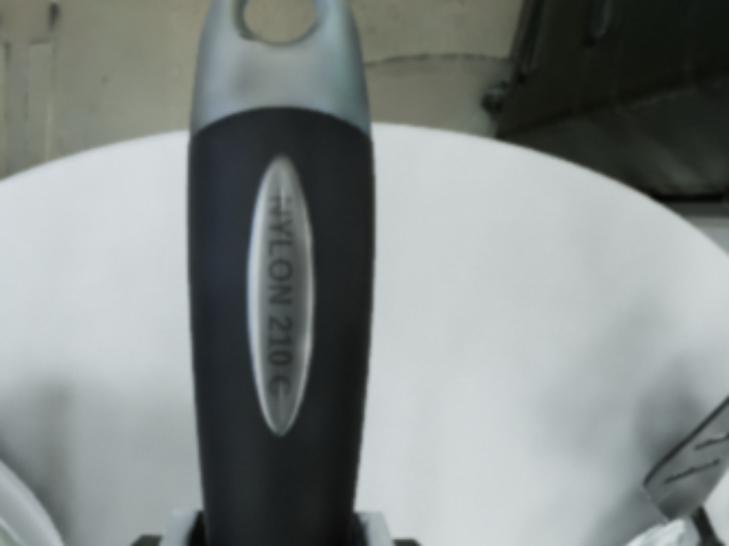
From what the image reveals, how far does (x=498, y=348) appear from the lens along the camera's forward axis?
19.6 cm

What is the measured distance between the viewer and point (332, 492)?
74 millimetres

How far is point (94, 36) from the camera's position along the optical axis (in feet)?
2.612

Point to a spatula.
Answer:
(686, 499)

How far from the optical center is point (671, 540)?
0.217m

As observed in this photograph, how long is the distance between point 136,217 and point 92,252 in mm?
21

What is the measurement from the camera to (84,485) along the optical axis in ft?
0.568

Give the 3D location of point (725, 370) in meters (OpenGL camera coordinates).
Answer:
(0.188, -0.047, -0.222)

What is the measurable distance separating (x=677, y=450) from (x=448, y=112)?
2.772 ft

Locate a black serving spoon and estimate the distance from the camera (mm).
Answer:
(300, 138), 70 mm

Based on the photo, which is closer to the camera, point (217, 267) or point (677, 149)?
point (217, 267)

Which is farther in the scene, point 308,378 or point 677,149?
point 677,149

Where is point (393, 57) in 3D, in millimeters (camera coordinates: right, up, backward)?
(63, 390, -897)

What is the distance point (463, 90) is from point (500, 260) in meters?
0.817

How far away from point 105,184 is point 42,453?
0.110 meters

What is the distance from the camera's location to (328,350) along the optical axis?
0.236 feet

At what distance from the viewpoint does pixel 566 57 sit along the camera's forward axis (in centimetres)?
66.2

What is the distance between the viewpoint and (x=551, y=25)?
73.4 cm

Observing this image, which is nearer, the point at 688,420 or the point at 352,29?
the point at 352,29
